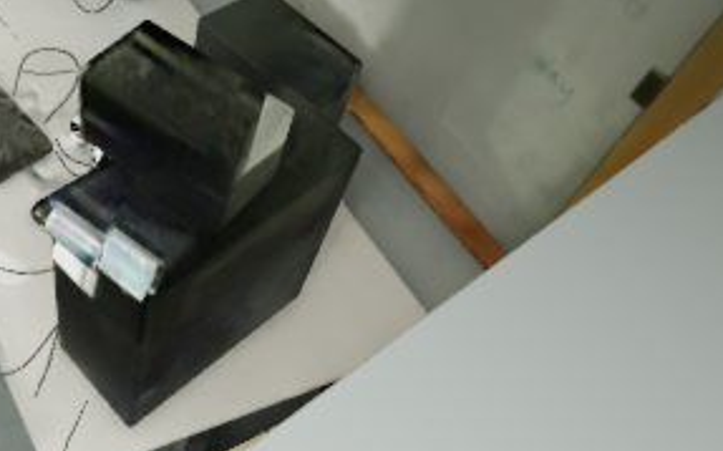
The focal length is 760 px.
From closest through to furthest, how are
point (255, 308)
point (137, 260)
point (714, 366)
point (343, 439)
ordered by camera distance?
point (343, 439)
point (714, 366)
point (137, 260)
point (255, 308)

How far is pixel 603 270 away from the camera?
44.0 cm

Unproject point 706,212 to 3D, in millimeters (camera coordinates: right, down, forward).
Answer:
(200, -8, 491)

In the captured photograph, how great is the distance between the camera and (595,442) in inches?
14.74

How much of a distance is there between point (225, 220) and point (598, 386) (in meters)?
0.595

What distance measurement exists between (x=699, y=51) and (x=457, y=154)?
0.441 metres

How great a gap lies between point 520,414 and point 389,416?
6.4 centimetres

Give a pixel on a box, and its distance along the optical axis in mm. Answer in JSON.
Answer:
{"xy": [165, 137], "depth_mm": 850}

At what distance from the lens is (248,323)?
1.250 meters

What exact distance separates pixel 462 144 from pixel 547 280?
891 millimetres

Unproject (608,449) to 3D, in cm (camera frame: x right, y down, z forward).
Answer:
(11.0, 10.3, 37.4)

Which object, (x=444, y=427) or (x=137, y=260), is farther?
(x=137, y=260)

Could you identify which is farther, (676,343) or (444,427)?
(676,343)

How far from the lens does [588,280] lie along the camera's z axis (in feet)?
1.418

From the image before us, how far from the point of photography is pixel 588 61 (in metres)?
1.060

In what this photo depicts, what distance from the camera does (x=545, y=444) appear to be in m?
0.365

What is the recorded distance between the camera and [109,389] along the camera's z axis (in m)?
1.114

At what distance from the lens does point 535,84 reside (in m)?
1.139
